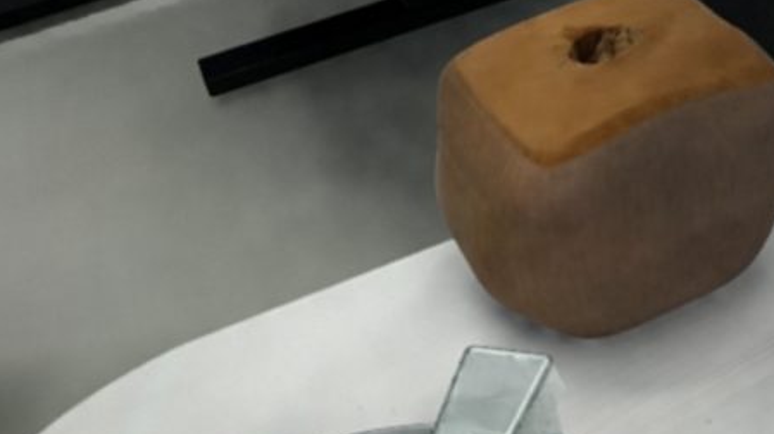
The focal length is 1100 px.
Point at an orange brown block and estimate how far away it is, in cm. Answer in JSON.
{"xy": [640, 216], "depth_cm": 20.1}
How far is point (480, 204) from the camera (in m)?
0.210
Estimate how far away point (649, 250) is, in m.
0.206
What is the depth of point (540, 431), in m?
0.186
